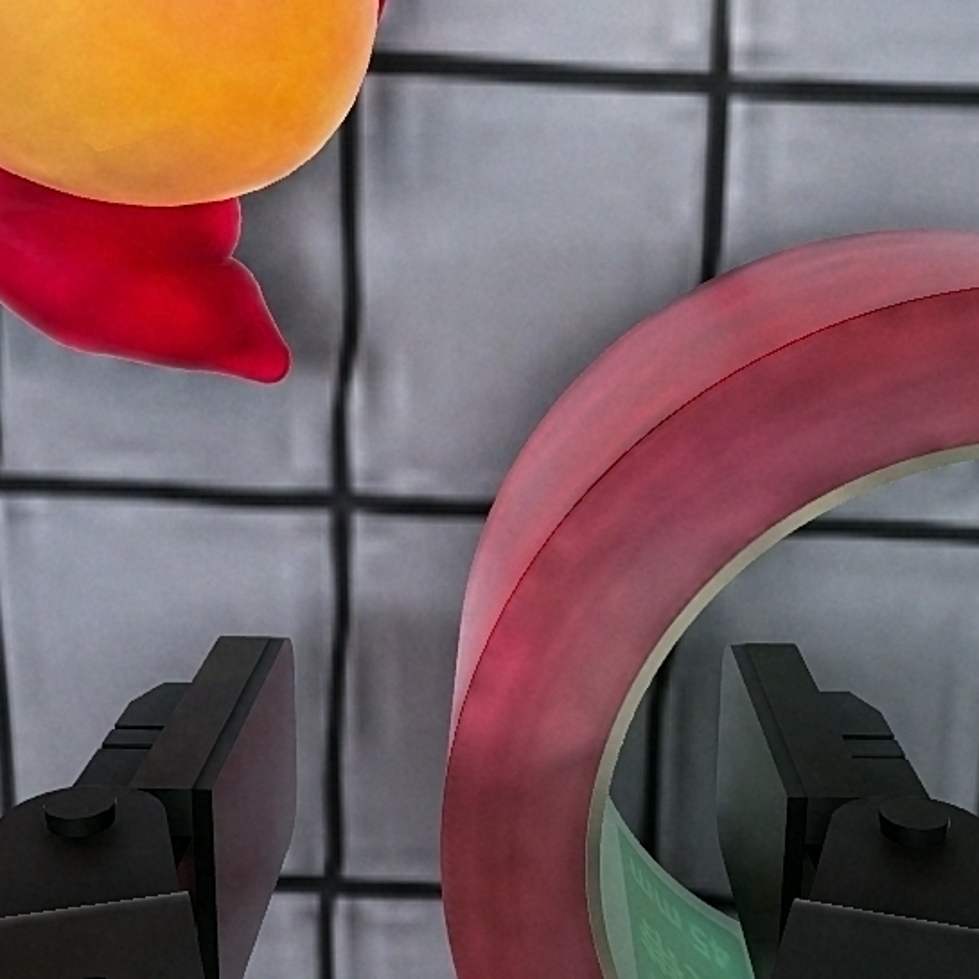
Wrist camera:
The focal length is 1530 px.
Query: displacement to pixel (554, 428), fingertip origin, gripper axes
Report lengths in cm. Roughly is fine. Spell it out.
Result: zero centimetres to the right, three centimetres up, one centimetre forward
Query: Do we move right or left to line up with pixel (676, 951)?
Result: right
Query: I need to line up with pixel (737, 949). How far sideways? Report lengths in cm. Roughly is fine. Spell it out.
Result: three centimetres to the right
